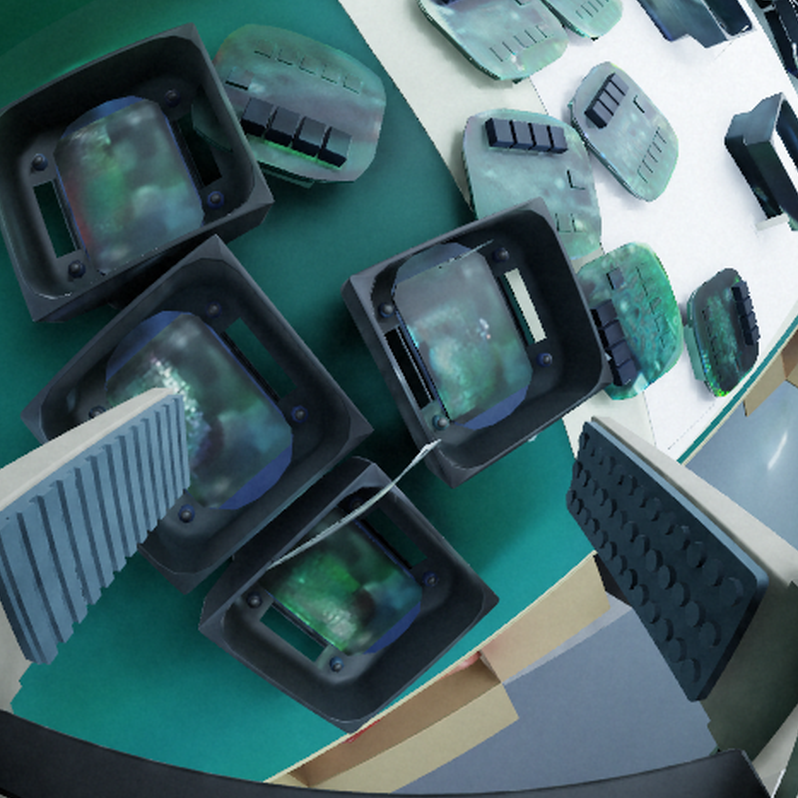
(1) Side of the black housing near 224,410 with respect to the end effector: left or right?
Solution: left
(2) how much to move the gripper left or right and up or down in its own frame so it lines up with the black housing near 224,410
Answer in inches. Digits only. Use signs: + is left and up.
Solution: 2.4, -0.7
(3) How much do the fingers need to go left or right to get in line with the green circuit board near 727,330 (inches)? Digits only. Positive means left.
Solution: -9.4
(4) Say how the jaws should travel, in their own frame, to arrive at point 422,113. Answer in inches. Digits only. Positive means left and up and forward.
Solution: -0.8, 4.6, 5.8
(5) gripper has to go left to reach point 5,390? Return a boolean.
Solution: true
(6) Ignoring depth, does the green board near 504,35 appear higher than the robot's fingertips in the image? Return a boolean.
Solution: true
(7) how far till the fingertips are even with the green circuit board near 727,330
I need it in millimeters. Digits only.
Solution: 185
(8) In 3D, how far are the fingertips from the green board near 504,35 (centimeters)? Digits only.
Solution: 24.7
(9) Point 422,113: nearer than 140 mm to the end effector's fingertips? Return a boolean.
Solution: false
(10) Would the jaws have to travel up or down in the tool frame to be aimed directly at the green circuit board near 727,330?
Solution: up
